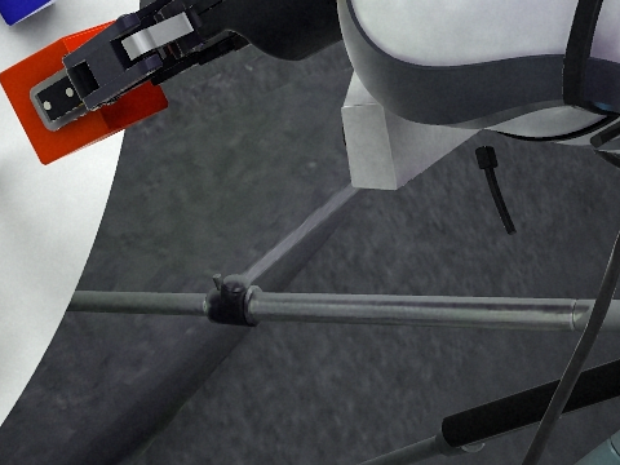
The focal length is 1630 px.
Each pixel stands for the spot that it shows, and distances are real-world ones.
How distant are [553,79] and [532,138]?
0.081 m

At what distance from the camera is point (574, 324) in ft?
3.950

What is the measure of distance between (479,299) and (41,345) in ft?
1.556

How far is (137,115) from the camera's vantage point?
78.2cm

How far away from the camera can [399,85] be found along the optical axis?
532mm

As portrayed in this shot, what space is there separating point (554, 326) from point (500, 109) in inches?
28.08

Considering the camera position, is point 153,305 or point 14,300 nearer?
point 14,300

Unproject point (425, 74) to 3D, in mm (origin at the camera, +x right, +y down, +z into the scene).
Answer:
(37, -50, 521)

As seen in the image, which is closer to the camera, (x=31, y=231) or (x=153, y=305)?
(x=31, y=231)

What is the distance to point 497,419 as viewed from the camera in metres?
1.279

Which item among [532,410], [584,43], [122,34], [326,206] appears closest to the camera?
[584,43]

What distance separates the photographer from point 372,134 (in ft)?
2.159

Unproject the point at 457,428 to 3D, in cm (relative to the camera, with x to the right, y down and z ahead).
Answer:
(11.8, 15.6, 130.3)

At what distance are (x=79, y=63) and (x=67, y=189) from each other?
0.623 ft

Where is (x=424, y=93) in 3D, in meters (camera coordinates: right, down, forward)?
(0.037, -0.045, 0.527)

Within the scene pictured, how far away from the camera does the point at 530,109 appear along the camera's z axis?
52.0 centimetres

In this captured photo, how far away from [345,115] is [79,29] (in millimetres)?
336

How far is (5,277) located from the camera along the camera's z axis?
0.849m

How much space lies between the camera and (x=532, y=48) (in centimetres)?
50.1

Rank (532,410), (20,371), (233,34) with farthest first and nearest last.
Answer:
(532,410)
(20,371)
(233,34)

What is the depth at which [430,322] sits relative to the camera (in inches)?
49.51

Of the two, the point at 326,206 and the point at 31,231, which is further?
the point at 326,206
